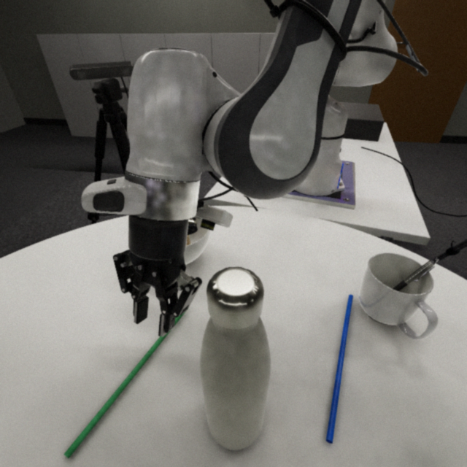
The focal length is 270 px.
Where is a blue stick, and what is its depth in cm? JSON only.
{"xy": [335, 395], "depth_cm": 36.5}
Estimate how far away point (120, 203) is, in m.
0.30
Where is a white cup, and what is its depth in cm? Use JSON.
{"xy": [391, 301], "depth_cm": 40.6}
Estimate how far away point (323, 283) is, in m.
0.54
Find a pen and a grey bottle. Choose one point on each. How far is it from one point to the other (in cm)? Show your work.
Pen: at (406, 282), depth ≈ 43.6 cm
Grey bottle: at (227, 394), depth ≈ 23.4 cm
Difference in the image plane ≈ 28.8 cm
Depth difference = 43.6 - 23.4 = 20.2 cm
Distance = √(difference in the image plane² + depth difference²) = √(28.8² + 20.2²) = 35.2 cm
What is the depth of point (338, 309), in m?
0.49
